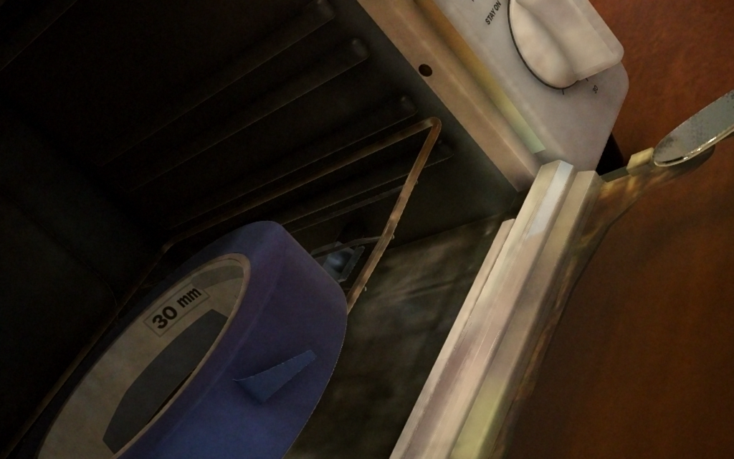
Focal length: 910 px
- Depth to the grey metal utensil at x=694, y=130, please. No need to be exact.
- The picture puts the grey metal utensil at x=694, y=130 at a depth of 10 inches.
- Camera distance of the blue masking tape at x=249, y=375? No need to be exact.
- The blue masking tape at x=249, y=375 sits 8 inches from the camera.
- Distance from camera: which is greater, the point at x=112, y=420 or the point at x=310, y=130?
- Of the point at x=112, y=420 and the point at x=310, y=130, the more remote from the camera is the point at x=310, y=130.
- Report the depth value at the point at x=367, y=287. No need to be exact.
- The depth of the point at x=367, y=287 is 14 inches.
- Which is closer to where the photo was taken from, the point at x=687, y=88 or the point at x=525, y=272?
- Comparing the point at x=687, y=88 and the point at x=525, y=272, the smaller distance from the camera belongs to the point at x=525, y=272.
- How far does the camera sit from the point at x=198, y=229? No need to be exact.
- By my estimate, the point at x=198, y=229 is 16 inches from the camera.
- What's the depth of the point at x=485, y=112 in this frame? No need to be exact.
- The distance between the lens and the point at x=485, y=112 is 11 inches.
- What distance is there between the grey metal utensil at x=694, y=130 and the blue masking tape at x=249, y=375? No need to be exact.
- Going straight from the grey metal utensil at x=694, y=130 to the blue masking tape at x=249, y=375 covers 6 inches.
